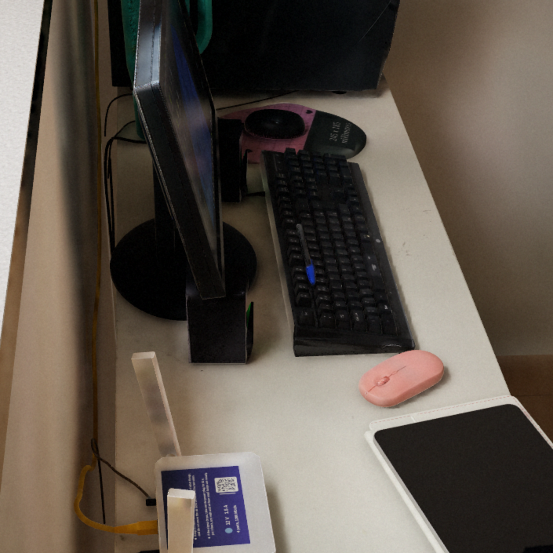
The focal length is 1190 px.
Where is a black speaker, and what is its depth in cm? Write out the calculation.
Position in the image: (227, 328)
Opposite edges: (186, 314), (253, 314)
Size in the image = 253 - 186 = 67 px
Physical size ≈ 8.2 cm
Distance = focal length · physical size / size in the image = 1190 · 8.2 / 67 = 145.6 cm
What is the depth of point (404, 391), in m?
1.352
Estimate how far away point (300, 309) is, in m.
1.432
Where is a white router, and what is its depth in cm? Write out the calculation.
Position in the image: (210, 531)
Opposite edges: (154, 478), (261, 464)
Size in the image = √((261 - 154)² + (478 - 464)²) = 108 px
Physical size ≈ 10.9 cm
Distance = focal length · physical size / size in the image = 1190 · 10.9 / 108 = 120.1 cm
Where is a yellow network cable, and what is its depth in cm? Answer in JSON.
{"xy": [98, 161], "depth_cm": 181.8}
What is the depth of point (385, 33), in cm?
187.9
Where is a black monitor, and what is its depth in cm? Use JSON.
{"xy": [182, 132], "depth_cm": 129.3}
